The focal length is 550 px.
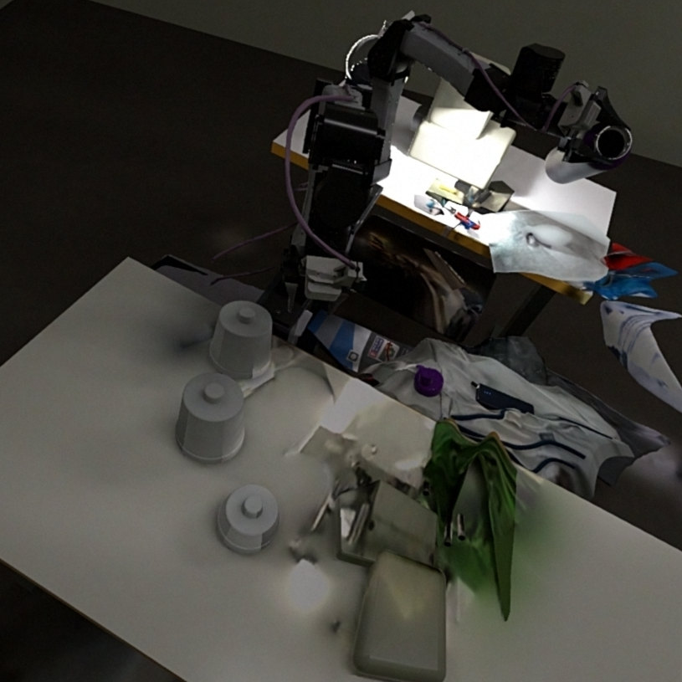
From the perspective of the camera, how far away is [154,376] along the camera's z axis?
3.475 feet

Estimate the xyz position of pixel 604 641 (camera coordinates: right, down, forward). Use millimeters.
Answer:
(443, 506, 960)

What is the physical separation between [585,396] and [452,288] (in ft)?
1.971

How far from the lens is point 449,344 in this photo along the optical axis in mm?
1409

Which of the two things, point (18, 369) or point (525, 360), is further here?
point (525, 360)

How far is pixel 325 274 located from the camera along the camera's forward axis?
665 millimetres

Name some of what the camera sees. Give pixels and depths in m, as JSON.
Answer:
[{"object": "short tapered cylinder", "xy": [247, 509], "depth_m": 0.861}, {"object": "green cloth", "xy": [443, 461], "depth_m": 1.080}, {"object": "purple thermos lid", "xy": [425, 386], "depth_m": 1.241}, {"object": "grey-white sheet", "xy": [510, 245], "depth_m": 1.479}]

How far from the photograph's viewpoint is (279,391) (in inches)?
43.58

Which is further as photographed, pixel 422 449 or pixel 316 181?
pixel 422 449

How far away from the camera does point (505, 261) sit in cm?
147.6

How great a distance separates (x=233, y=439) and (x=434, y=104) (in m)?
1.136

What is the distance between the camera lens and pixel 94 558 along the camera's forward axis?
84.2cm

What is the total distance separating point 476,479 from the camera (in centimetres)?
109.1

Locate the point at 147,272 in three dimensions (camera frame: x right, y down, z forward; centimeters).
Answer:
(-43.3, -15.4, 121.4)

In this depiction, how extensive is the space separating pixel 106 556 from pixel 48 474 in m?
0.176

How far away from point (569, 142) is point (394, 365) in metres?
0.591

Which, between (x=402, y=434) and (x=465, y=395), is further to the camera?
(x=465, y=395)

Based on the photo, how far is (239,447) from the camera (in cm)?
99.8
